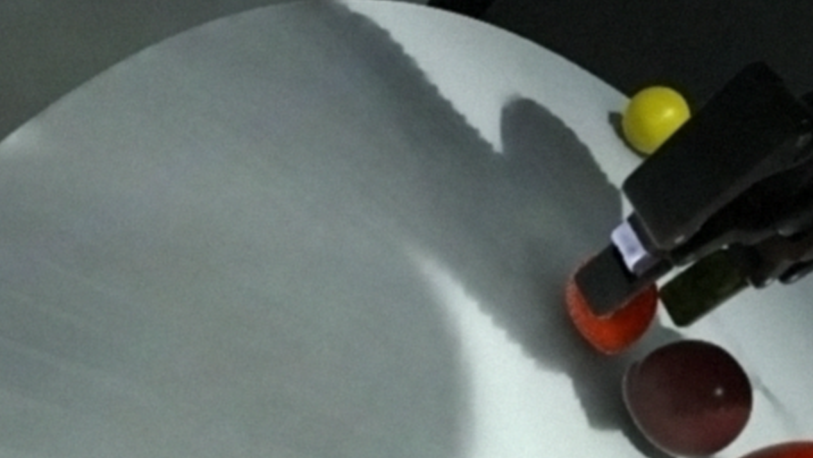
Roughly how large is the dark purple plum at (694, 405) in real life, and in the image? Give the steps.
Physical span ≈ 4.7 cm
Edges: (660, 347), (721, 450)
Apparent span = √((721 − 660)² + (450 − 347)²) = 120 px
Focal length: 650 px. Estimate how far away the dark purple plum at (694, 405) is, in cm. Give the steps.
Distance from the camera = focal length × physical span ÷ apparent span = 650 × 4.7 ÷ 120 = 25.5 cm
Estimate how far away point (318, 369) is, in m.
0.188
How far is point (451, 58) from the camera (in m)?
0.392
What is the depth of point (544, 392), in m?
0.256
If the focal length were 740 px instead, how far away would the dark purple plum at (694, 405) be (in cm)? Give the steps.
Distance from the camera = focal length × physical span ÷ apparent span = 740 × 4.7 ÷ 120 = 29.0 cm
